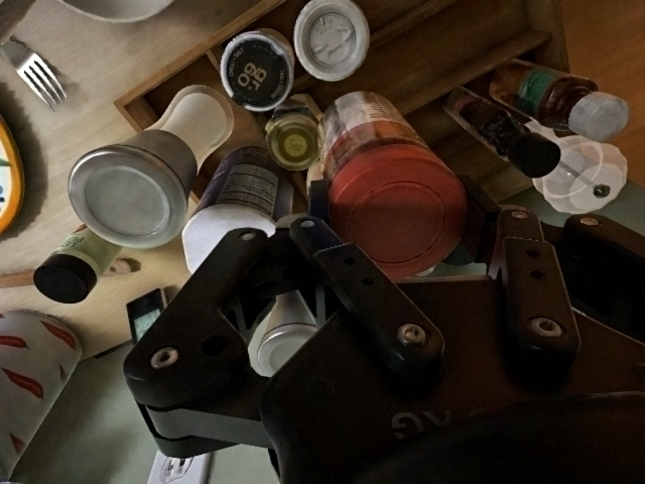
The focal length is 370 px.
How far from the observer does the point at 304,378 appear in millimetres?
69

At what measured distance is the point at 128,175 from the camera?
0.656 ft

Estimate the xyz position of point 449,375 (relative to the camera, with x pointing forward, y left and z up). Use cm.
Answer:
(6.9, -2.4, -2.5)

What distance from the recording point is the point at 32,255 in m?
0.462

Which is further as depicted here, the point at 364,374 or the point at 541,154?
the point at 541,154

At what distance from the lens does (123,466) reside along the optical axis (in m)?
0.371

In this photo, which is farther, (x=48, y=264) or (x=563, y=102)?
(x=48, y=264)

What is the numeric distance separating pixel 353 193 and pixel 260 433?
86 mm

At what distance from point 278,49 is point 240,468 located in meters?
0.330

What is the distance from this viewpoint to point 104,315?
1.711ft

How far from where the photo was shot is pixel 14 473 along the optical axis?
17.74 inches

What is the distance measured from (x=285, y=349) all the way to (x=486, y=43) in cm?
32.6

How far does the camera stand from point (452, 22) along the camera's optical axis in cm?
32.9

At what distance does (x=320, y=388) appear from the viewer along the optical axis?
0.221 ft

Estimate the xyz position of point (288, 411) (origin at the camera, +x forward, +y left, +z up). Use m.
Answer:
(0.064, 0.006, -0.029)

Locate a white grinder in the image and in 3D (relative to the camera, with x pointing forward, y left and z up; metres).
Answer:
[199,126], at (0.290, 0.098, 0.091)

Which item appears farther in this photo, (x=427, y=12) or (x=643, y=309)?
(x=427, y=12)

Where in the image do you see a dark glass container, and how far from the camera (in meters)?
(498, 139), 0.277 meters

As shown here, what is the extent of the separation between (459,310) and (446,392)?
23mm
